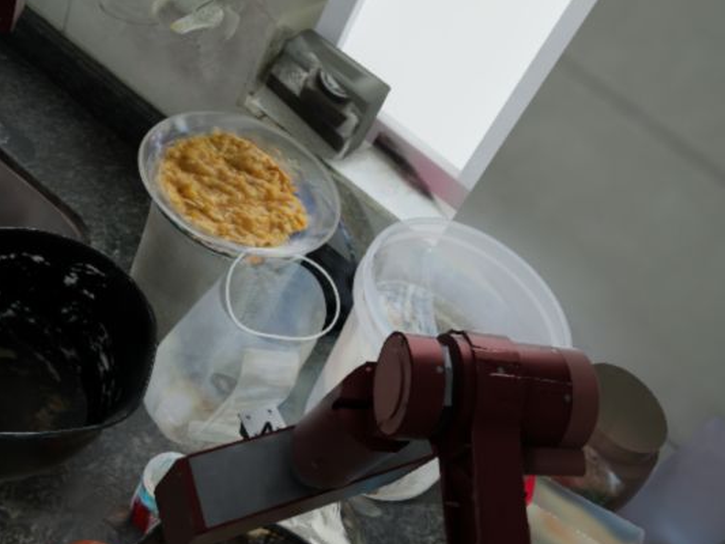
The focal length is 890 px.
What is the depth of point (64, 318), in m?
0.91
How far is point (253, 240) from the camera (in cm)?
92.5
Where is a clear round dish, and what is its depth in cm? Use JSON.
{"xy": [162, 136], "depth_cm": 95.8}
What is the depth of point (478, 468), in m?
0.40
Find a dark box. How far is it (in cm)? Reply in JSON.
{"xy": [344, 117], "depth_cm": 109.3}
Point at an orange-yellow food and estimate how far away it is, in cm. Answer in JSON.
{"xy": [248, 207], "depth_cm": 95.2}
